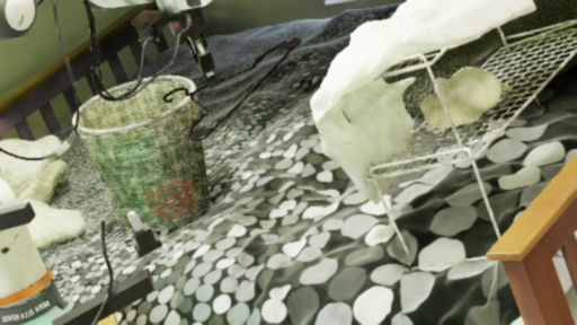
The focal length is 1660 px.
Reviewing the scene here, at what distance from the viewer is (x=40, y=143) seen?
402.1cm

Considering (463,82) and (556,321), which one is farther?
(463,82)

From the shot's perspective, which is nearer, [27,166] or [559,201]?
[559,201]

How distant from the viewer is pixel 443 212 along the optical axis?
306.0 cm

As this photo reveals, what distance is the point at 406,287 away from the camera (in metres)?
2.930

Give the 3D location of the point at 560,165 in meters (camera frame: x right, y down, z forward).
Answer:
(0.505, 0.005, 3.086)

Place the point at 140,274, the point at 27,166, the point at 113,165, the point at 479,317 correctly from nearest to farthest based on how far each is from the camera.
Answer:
the point at 140,274 → the point at 479,317 → the point at 113,165 → the point at 27,166

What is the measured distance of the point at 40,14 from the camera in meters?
4.731

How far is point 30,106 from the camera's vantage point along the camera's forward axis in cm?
449.5

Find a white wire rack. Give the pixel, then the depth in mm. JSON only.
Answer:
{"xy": [402, 161], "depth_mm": 2940}

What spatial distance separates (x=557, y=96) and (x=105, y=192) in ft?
3.749

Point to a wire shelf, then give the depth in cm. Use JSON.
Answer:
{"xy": [380, 76], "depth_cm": 286.6}

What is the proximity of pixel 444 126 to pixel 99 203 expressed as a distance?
3.932ft

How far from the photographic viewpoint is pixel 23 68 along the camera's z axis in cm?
467.3

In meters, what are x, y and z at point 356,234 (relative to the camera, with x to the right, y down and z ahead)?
(0.130, 0.137, 3.182)

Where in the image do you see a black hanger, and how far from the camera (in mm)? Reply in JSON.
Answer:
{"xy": [193, 134], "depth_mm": 3132}

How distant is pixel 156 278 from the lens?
3355 millimetres

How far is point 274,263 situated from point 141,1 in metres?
0.559

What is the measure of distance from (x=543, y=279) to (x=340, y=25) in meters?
2.009

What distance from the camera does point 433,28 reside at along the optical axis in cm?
282.8
